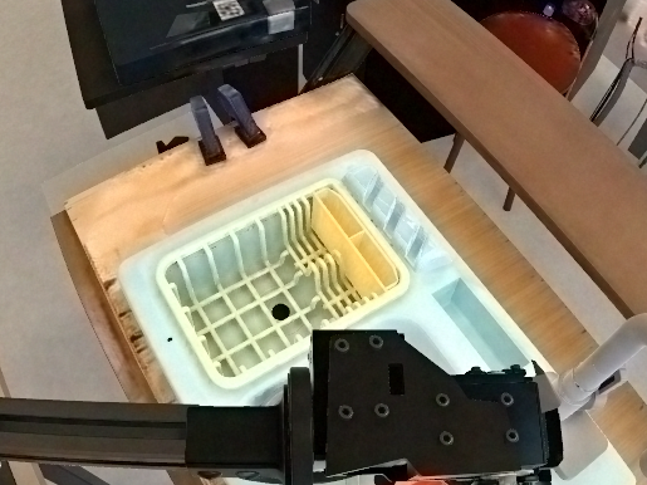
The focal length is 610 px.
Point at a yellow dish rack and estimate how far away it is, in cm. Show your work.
Pixel: (339, 235)
Opposite edges: (183, 332), (373, 225)
Span in pixels = sqrt((373 - 183)**2 + (332 - 225)**2) = 218 px
Actual span ~ 18.1 cm
Distance = focal length * actual span / span in pixels = 610 * 18.1 / 218 = 50.6 cm
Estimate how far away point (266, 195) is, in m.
0.525
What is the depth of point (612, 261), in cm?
50.7
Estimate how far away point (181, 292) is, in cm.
51.8
